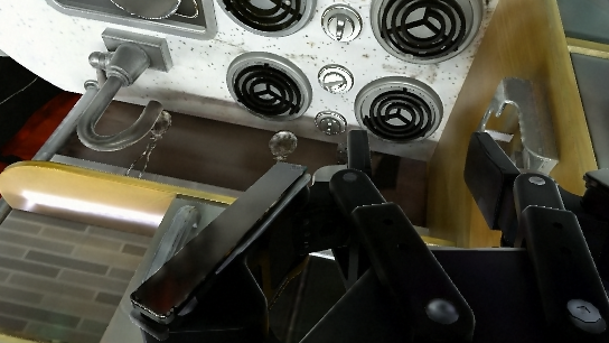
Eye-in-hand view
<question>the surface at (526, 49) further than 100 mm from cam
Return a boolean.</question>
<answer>True</answer>
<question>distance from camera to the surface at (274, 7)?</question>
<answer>528 mm</answer>
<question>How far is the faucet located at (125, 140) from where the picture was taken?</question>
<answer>537 mm</answer>
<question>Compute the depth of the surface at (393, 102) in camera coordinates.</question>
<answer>616 mm</answer>
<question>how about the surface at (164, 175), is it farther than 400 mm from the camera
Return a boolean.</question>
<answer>True</answer>
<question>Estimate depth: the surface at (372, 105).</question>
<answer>617 mm</answer>
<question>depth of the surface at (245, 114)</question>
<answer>728 mm</answer>
